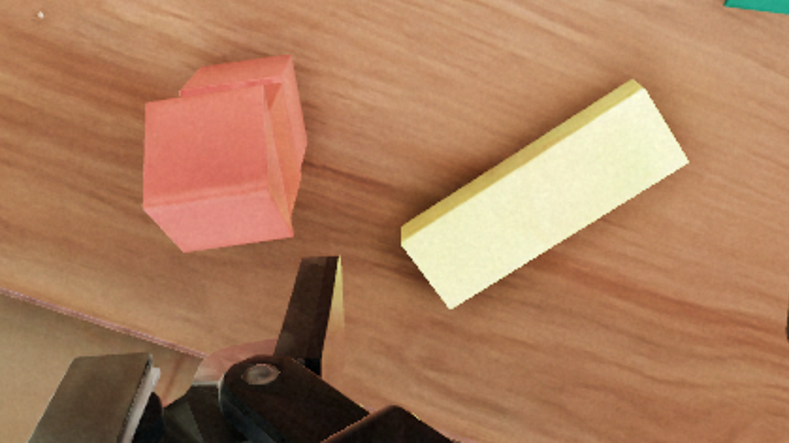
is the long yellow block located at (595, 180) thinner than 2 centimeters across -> nope
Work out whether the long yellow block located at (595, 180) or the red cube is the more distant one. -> That's the long yellow block.
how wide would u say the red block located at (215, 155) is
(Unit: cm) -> Around 3 centimeters, I'd say.
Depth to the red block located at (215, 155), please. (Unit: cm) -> 19 centimeters.
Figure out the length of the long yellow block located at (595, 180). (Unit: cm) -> My estimate is 9 centimeters.
